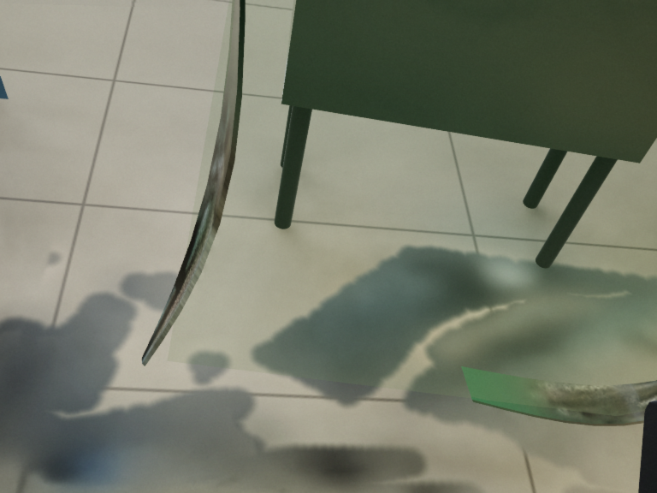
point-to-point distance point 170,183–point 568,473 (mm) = 749
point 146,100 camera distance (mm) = 1312
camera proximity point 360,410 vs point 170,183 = point 360,410
